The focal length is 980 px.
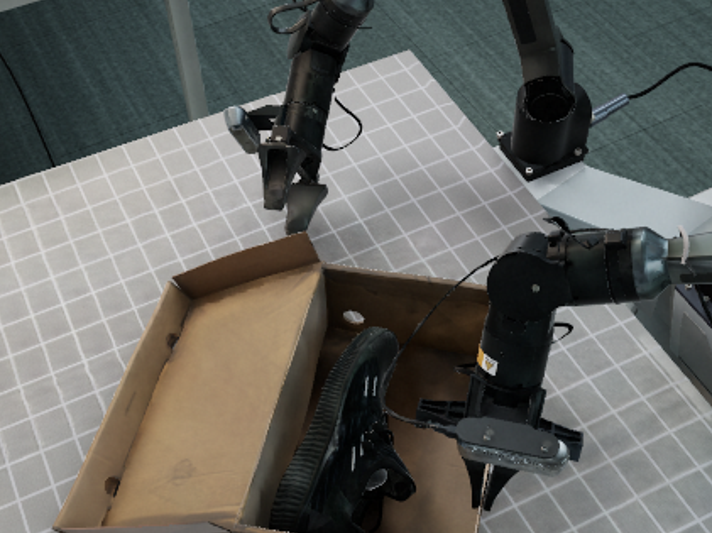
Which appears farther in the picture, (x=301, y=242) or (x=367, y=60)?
(x=367, y=60)

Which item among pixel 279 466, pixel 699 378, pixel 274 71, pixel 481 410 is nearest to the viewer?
pixel 481 410

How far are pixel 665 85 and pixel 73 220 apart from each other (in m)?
1.772

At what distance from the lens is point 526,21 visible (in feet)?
3.726

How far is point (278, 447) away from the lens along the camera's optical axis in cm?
98.6

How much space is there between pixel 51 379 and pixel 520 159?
65.7 cm

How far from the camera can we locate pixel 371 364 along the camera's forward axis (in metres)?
1.013

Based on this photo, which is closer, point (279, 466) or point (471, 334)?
point (279, 466)

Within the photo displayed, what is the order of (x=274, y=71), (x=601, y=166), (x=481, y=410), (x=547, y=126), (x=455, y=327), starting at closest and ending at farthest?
(x=481, y=410), (x=455, y=327), (x=547, y=126), (x=601, y=166), (x=274, y=71)

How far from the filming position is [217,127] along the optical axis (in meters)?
1.390

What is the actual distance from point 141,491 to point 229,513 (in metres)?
0.150

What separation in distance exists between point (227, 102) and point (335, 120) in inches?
48.55

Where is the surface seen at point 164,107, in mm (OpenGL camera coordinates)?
(-499, 415, -2560)

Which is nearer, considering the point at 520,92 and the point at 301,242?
the point at 301,242

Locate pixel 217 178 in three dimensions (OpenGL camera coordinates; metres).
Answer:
(-0.188, 0.119, -1.325)

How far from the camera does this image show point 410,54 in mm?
1481

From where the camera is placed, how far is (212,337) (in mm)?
1099

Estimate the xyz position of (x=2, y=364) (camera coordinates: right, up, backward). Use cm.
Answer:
(-41.6, -11.5, -113.6)

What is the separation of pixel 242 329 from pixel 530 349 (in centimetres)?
38.1

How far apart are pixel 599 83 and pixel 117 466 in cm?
190.3

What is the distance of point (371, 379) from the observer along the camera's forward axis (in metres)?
1.005

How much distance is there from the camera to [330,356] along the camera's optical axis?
112.9 centimetres

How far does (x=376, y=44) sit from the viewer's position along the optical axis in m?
2.700
